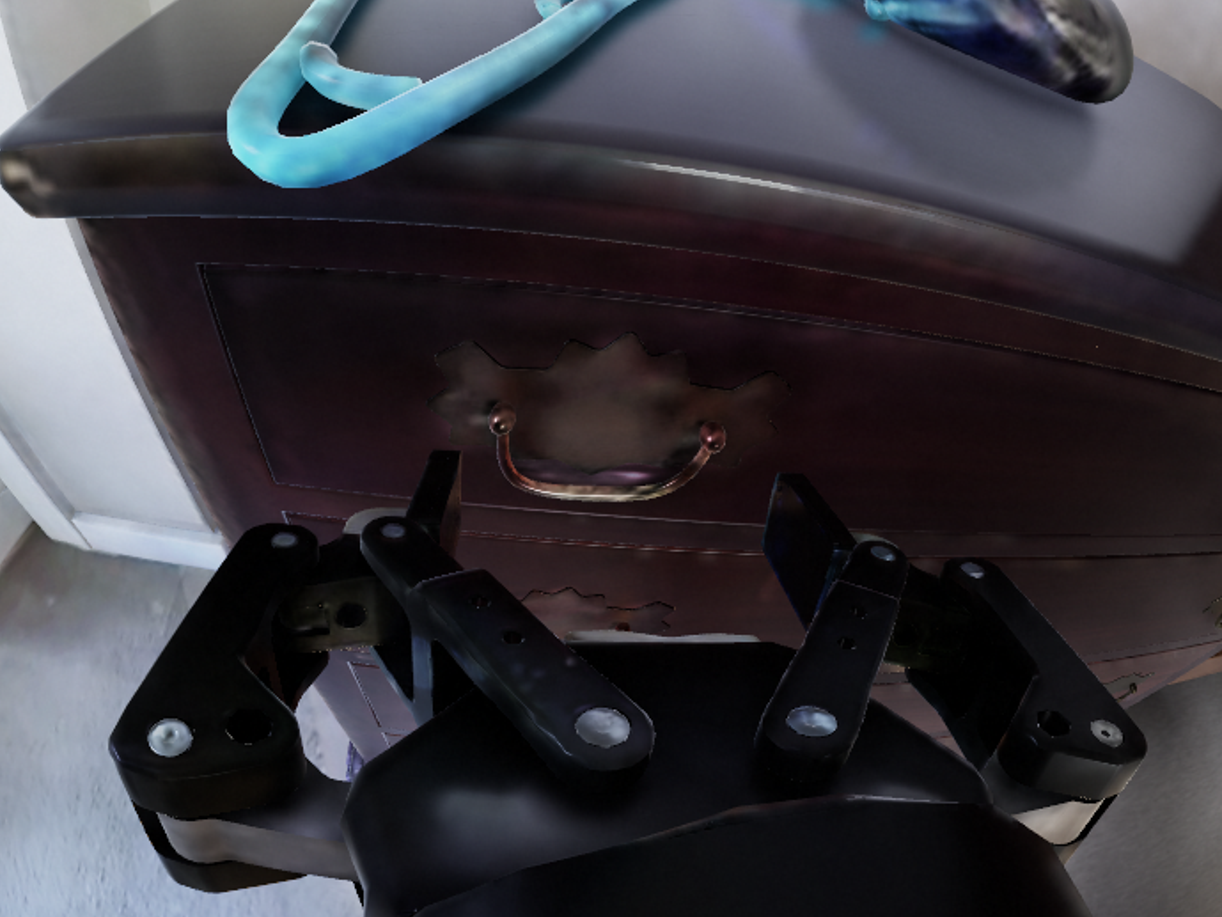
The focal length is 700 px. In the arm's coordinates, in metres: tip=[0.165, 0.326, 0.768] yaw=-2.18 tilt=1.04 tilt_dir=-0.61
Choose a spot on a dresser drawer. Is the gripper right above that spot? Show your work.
Dresser drawer: at (481, 366)
Going straight down, the gripper lands at: (521, 815)
Gap right in the picture ≈ -0.036 m
Gap up in the picture ≈ 0.029 m
Picture right, in the arm's axes = (cos(yaw), sin(yaw)) = (cos(-2.18), sin(-2.18)) = (-0.572, -0.820)
Picture up, in the arm's axes = (-sin(yaw), cos(yaw)) = (0.820, -0.572)
Move = gap right * picture right + gap up * picture up = -0.036 * (-0.572, -0.820) + 0.029 * (0.820, -0.572) = (0.044, 0.013) m
New position = tip + move = (0.165, 0.326) + (0.044, 0.013) = (0.209, 0.339) m
Length of the move = sqrt(0.044^2 + 0.013^2) = 0.046 m
Lined up (within 0.02 m)? 0.046 >= 0.02, so no
